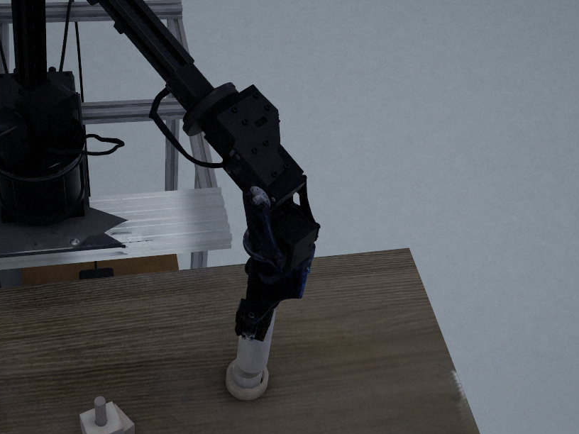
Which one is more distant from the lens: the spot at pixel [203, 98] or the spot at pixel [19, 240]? The spot at pixel [19, 240].
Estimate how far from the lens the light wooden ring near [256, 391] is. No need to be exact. 0.83 m.
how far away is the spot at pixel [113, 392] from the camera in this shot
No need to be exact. 0.82 m.
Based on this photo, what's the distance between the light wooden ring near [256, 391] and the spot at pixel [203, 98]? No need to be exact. 0.33 m.
